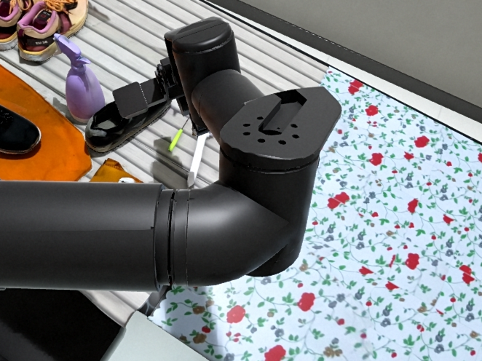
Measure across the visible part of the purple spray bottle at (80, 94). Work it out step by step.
Physical span ≈ 8.1 cm
Edge pixels: (65, 97), (102, 91)
Span in the image = √((102 - 65)² + (97 - 91)²) = 37 px
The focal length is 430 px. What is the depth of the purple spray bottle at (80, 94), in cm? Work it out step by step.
Distance = focal length · physical span / span in the image = 430 · 8.1 / 37 = 94.1 cm
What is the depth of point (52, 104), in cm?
101.5
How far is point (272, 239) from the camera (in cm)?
32.2
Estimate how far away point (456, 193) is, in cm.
101.3
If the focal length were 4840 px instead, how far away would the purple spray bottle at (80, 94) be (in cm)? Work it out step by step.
Distance = focal length · physical span / span in the image = 4840 · 8.1 / 37 = 1059.6 cm
